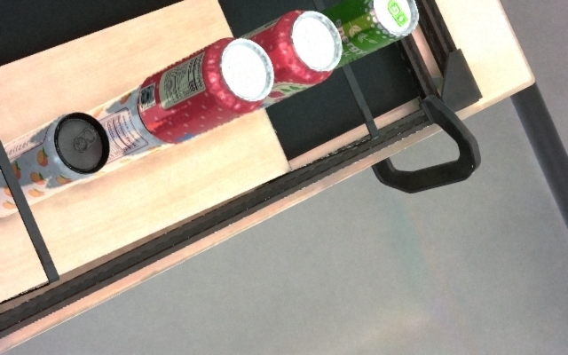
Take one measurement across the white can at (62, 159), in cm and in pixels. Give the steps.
True size ≈ 5.7 cm
Edges: (46, 123), (74, 184)
Size in pixels = sqrt((74 - 46)^2 + (184 - 123)^2) = 67 px
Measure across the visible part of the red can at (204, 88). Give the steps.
True size ≈ 6.6 cm
Edges: (188, 55), (223, 125)
Size in pixels = sqrt((223 - 188)^2 + (125 - 55)^2) = 78 px
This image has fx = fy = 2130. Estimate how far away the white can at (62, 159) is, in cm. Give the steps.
Depth = focal length * true size / size in pixels = 2130 * 5.7 / 67 = 181.2 cm
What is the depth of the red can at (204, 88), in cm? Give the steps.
Depth = focal length * true size / size in pixels = 2130 * 6.6 / 78 = 180.2 cm
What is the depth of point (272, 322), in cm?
319.5
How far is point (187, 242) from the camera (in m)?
2.06
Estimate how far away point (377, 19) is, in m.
1.84
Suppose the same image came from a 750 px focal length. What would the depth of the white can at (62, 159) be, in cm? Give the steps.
Depth = focal length * true size / size in pixels = 750 * 5.7 / 67 = 63.8 cm
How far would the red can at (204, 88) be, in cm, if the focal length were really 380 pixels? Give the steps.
Depth = focal length * true size / size in pixels = 380 * 6.6 / 78 = 32.2 cm
